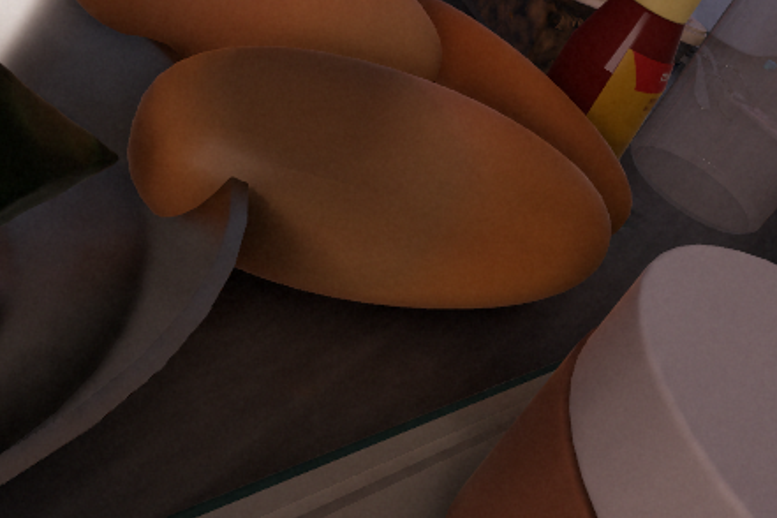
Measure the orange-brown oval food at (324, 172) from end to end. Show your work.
Physical span ≈ 15.1 cm
Endpoints: (132, 124), (609, 244)
Span in pixels = √((609 − 132)² + (244 − 124)²) = 492 px
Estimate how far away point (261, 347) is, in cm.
19.7
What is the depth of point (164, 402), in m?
0.17
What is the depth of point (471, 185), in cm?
19.5
